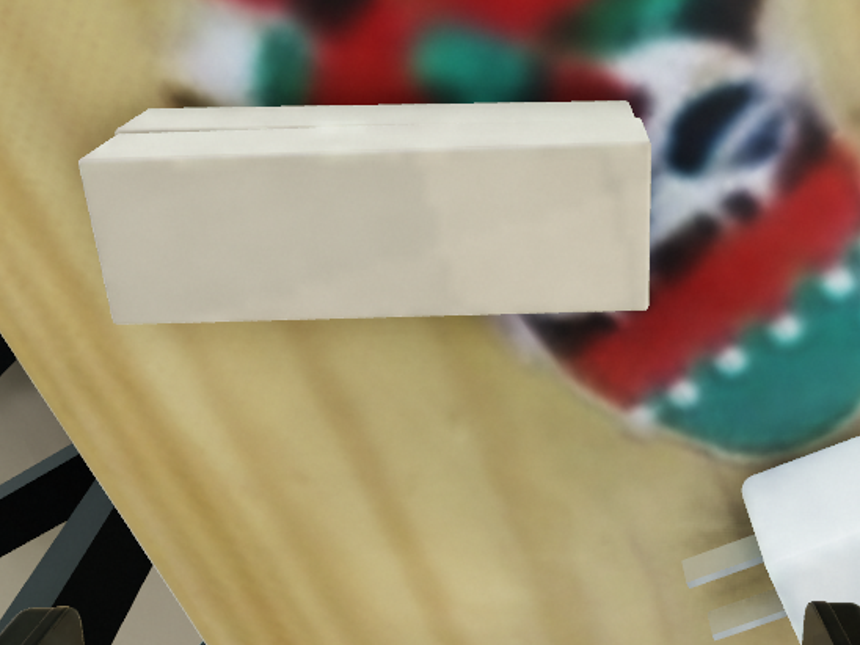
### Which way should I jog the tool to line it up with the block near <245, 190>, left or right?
left

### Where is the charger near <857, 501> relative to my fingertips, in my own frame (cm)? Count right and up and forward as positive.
[6.4, 0.3, 3.0]

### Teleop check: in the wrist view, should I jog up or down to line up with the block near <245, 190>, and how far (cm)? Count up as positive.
5.6

